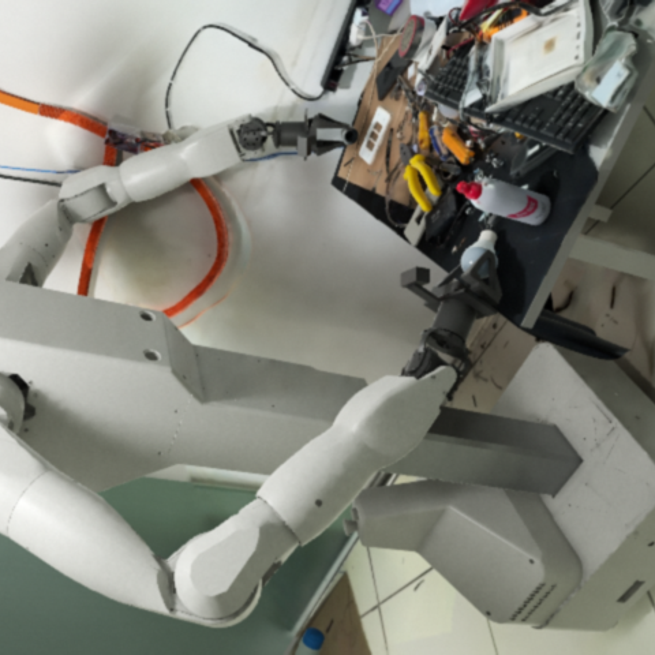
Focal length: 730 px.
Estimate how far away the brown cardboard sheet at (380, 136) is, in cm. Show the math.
Physical span ≈ 20.3 cm
Endpoints: (359, 185), (396, 101)
Apparent span = √((396 − 359)² + (185 − 101)²) = 92 px
Depth = focal length × physical span / apparent span = 730 × 20.3 / 92 = 161.1 cm
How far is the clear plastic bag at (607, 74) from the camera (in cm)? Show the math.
Physical span ≈ 10.5 cm
Endpoints: (592, 102), (631, 33)
Apparent span = √((631 − 592)² + (102 − 33)²) = 79 px
Depth = focal length × physical span / apparent span = 730 × 10.5 / 79 = 97.0 cm
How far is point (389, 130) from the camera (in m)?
1.612
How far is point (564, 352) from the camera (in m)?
1.748
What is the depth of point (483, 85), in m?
1.199
